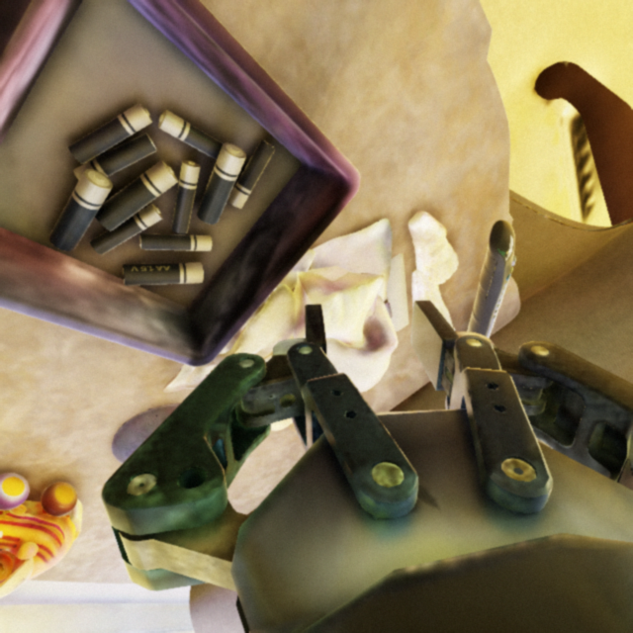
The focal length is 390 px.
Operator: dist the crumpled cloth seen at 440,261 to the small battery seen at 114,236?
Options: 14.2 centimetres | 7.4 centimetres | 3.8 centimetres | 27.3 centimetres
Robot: 27.3 centimetres
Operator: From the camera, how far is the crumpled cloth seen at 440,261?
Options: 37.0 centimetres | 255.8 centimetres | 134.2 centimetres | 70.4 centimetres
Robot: 37.0 centimetres
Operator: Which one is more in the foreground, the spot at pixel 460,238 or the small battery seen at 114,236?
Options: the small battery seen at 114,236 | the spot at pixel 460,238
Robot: the small battery seen at 114,236
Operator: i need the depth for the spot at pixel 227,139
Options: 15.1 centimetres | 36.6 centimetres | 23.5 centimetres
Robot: 23.5 centimetres
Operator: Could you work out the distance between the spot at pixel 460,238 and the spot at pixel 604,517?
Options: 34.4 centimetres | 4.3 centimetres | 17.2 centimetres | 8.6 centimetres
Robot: 34.4 centimetres
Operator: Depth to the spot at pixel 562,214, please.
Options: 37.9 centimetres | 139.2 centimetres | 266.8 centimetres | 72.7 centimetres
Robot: 139.2 centimetres
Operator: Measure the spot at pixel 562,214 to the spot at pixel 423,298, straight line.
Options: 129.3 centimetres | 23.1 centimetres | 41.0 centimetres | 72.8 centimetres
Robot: 129.3 centimetres
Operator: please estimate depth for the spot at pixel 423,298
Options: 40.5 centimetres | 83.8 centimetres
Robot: 40.5 centimetres
